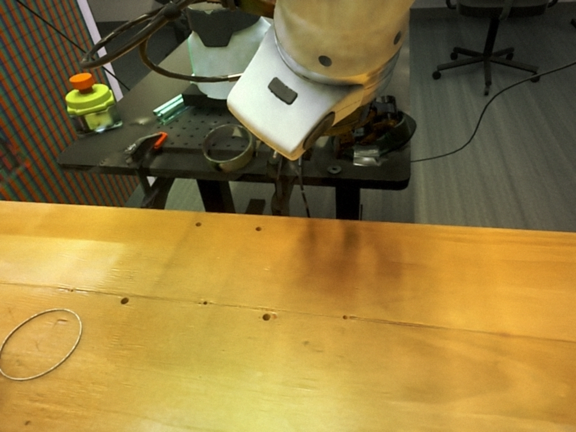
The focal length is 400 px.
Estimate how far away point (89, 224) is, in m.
0.543
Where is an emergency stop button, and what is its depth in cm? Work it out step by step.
Position in the image: (83, 101)
Edge pixels: (83, 73), (99, 133)
Apparent size = sqrt((99 - 83)^2 + (133 - 73)^2) = 62 px
True size ≈ 11.1 cm
Distance = focal length * true size / apparent size = 400 * 11.1 / 62 = 71.6 cm
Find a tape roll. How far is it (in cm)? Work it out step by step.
Position in the image: (215, 134)
Edge pixels: (203, 152), (252, 143)
Apparent size = sqrt((252 - 203)^2 + (152 - 143)^2) = 50 px
True size ≈ 7.9 cm
Distance = focal length * true size / apparent size = 400 * 7.9 / 50 = 63.2 cm
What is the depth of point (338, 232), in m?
0.489
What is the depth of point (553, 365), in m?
0.344
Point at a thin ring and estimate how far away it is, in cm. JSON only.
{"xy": [58, 365], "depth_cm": 38.6}
